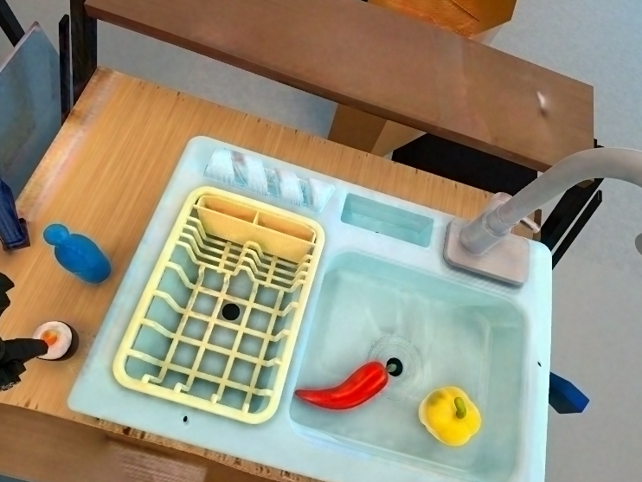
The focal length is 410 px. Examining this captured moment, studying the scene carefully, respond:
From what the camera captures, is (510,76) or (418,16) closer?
(510,76)

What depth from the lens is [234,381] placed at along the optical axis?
0.381 meters

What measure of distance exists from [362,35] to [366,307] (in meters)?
0.325

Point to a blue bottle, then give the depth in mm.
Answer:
(96,263), 380 mm

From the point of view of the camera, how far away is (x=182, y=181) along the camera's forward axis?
0.386 m

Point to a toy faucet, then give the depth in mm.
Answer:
[497,249], 407 mm

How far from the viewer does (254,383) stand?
375 mm

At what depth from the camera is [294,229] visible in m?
0.393

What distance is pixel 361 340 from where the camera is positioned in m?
0.421

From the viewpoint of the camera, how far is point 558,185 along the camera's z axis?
0.946 feet

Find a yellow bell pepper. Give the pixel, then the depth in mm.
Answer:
(439, 409), 347 mm

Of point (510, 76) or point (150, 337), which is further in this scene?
point (510, 76)

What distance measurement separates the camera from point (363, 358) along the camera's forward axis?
41.5cm

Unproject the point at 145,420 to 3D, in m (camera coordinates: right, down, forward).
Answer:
(-0.133, 0.137, 0.311)

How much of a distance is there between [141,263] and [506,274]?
0.337 meters

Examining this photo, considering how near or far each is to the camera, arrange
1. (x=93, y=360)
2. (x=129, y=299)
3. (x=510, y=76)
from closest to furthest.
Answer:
1. (x=93, y=360)
2. (x=129, y=299)
3. (x=510, y=76)

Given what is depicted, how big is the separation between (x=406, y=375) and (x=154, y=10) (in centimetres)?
47.9

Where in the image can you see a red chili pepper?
(359, 385)

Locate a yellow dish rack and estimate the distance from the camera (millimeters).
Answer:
(292, 232), 397 millimeters

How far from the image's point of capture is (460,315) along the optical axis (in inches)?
17.68

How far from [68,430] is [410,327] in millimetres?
345

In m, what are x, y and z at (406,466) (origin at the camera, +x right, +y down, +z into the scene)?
(0.069, 0.182, 0.331)
